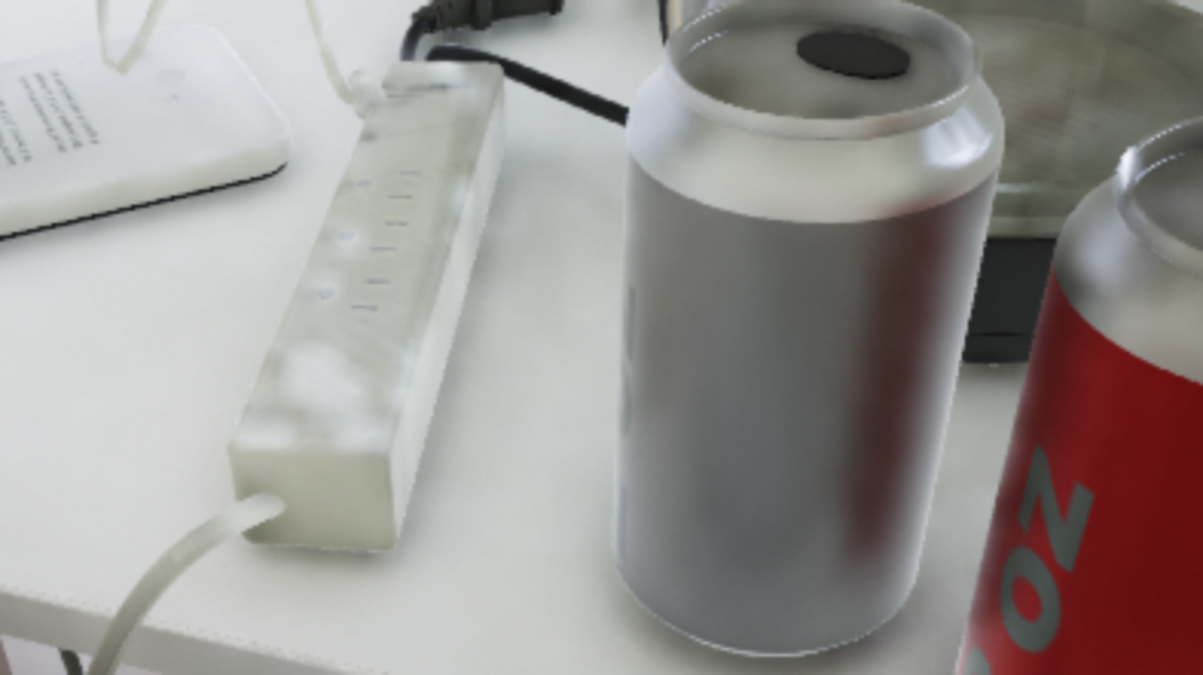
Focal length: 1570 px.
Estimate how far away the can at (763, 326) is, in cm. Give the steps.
Real span ~ 6.3 cm
Edge pixels: (619, 321), (964, 333)
Span in the image = sqrt((964 - 619)**2 + (333 - 321)**2) = 345 px
Distance from the camera = focal length * real span / span in the image = 1570 * 6.3 / 345 = 28.7 cm
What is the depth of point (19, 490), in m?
0.398
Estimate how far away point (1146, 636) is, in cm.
24.9
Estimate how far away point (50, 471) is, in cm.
40.3
